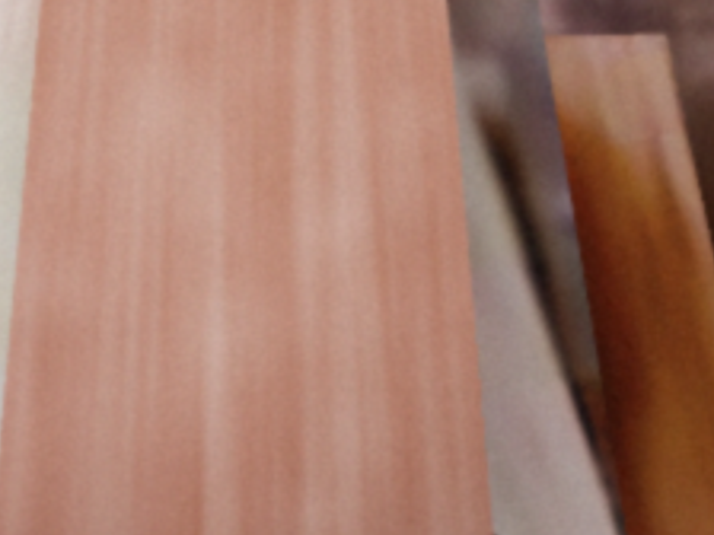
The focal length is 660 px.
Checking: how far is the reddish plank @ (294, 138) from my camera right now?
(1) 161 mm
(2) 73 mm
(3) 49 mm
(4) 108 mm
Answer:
4
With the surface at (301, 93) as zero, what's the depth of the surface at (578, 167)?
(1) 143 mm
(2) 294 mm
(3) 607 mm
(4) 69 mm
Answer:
1
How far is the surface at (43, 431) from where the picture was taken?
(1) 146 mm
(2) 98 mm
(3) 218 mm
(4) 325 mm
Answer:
2
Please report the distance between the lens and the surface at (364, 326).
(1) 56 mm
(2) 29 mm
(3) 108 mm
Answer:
3
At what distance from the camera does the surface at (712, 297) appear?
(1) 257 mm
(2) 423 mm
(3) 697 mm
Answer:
1
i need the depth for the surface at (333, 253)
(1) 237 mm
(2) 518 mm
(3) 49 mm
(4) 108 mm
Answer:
4
